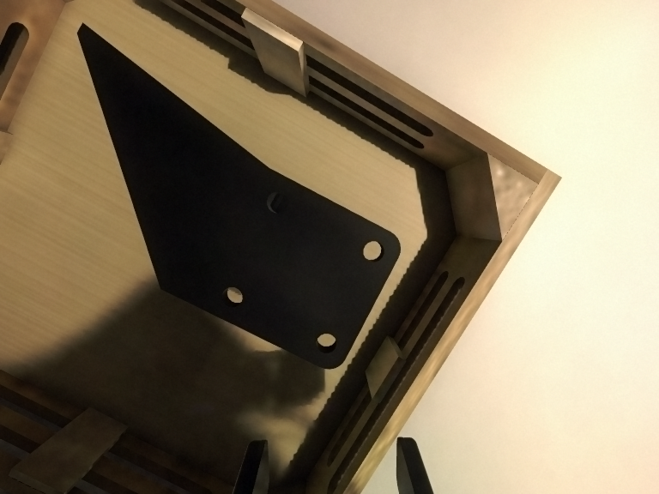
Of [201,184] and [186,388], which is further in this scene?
[186,388]

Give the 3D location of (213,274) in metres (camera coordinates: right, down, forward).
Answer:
(-0.041, 0.010, 0.102)

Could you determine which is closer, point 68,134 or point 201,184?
point 201,184

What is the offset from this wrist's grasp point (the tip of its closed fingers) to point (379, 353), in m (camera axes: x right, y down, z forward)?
(0.032, -0.009, 0.082)

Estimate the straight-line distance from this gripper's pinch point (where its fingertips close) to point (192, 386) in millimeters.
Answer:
132

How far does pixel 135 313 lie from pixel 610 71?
0.347 m

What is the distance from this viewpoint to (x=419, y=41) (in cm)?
18.2

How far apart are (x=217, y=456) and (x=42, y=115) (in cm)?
25.4

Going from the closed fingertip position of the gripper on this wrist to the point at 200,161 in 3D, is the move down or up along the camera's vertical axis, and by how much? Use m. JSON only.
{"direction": "up", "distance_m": 0.109}

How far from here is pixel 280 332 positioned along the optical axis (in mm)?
104

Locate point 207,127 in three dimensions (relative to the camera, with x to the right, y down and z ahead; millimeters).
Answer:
(-41, -40, 97)

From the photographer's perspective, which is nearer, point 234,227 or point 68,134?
point 234,227

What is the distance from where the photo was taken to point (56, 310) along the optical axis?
0.194 m

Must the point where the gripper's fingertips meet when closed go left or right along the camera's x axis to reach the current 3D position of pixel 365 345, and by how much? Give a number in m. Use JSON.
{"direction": "right", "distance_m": 0.023}

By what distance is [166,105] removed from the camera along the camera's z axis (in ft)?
0.317

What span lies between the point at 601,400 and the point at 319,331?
0.767 feet

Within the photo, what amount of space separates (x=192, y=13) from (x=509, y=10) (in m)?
0.193

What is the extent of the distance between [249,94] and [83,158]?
0.114m

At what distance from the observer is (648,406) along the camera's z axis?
0.674 ft

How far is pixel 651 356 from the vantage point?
202 mm

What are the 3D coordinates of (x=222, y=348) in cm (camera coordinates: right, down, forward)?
(-7.3, 6.9, 19.7)

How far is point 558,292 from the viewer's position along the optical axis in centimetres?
19.7

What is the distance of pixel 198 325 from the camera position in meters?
0.196

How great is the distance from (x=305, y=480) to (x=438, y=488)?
0.317 ft

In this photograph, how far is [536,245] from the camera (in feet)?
0.638
